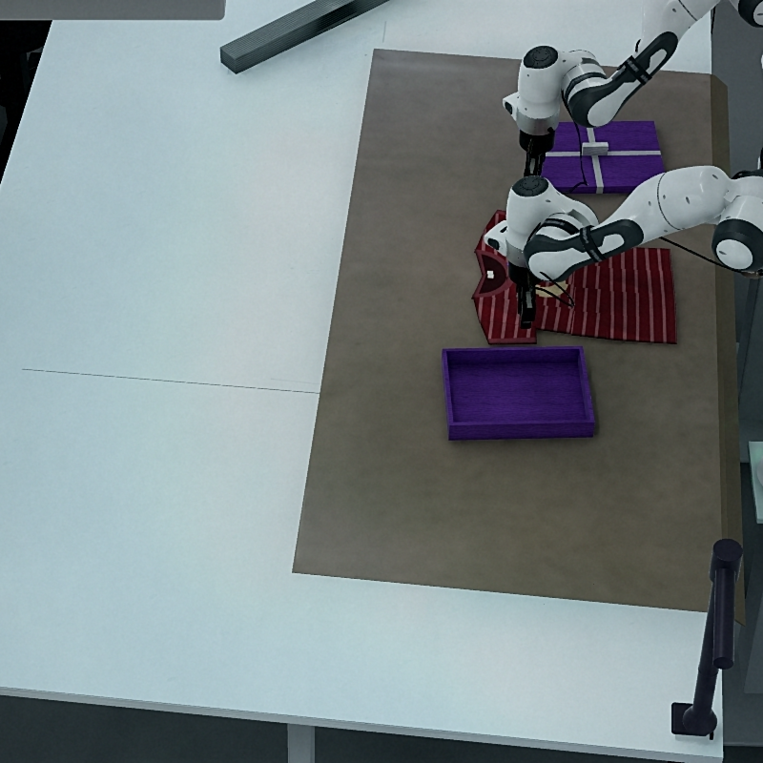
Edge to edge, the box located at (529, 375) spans 0.29 m.
